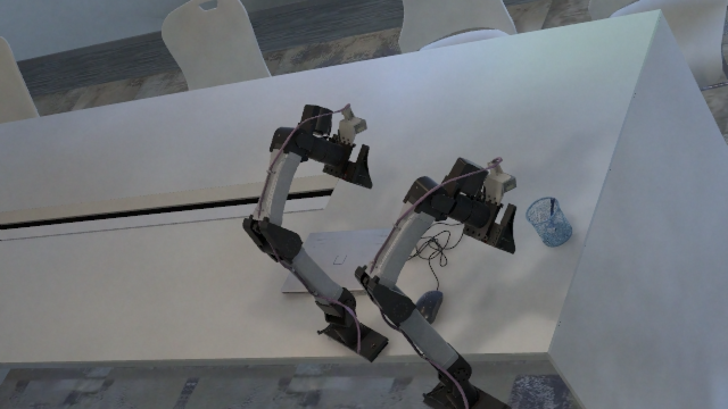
Q: ok so the blue mesh cup seen at (562, 227) and pixel (395, 250), which one is further away from the camera in this shot
Use a full sentence.
A: Ranking the blue mesh cup seen at (562, 227) and pixel (395, 250) by depth, the farther comes out as the blue mesh cup seen at (562, 227).
Q: Using depth, how far is pixel (395, 250) from the blue mesh cup seen at (562, 227)? I need it in meters. Use a full sentence.
A: Pixel (395, 250) and the blue mesh cup seen at (562, 227) sit about 0.71 m from each other.
Q: From where this photo was taken, how far away is pixel (279, 167)? I need it in meters. Use a full sentence.
A: Measured from the camera, pixel (279, 167) is 3.31 m away.
Q: What depth does the camera see pixel (348, 386) at? I need it in meters. Use a full sentence.
A: The z-distance from the camera to pixel (348, 386) is 5.10 m.
Q: Distance between pixel (273, 394) and pixel (283, 375) please
I need it in meters. Use a full sentence.
A: A straight line from pixel (273, 394) to pixel (283, 375) would be 0.09 m long.
Q: What's the as-the-crow-flies distance from pixel (640, 5) to pixel (348, 386)? I need it in meters. Use a full sentence.
A: Taking depth into account, pixel (640, 5) and pixel (348, 386) are 1.73 m apart.
Q: Pixel (283, 375) farther than pixel (640, 5) by? I need it in meters. Use a full sentence.
A: Along the optical axis, pixel (283, 375) is offset behind pixel (640, 5) by 0.75 m.
Q: Need depth of pixel (273, 394) from the camera. I need it in meters. Use a full sentence.
A: Pixel (273, 394) sits 5.28 m from the camera.
